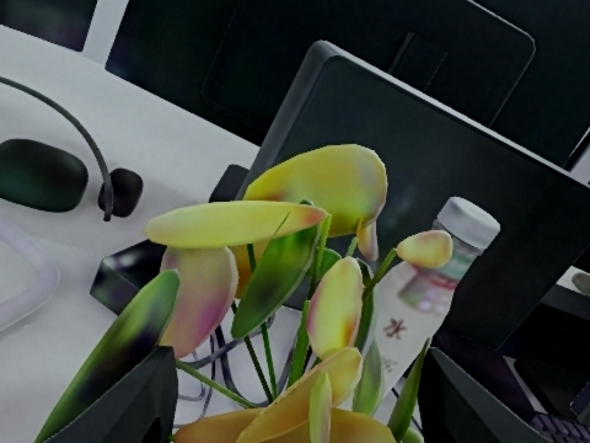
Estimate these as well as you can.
Prompt: whats closer to the camera the artificial flowers near (298,220) or pixel (336,25)
Response: artificial flowers near (298,220)

Prompt: Let me know the depth of pixel (128,267). Use metres. Just the number.
Response: 0.369

Prompt: How far is pixel (177,81) from me, looking through this camera? Use metres. Just the number.
Response: 0.581

Prompt: What's the depth of pixel (242,220) in this frame? Use metres. Just the number.
Response: 0.102

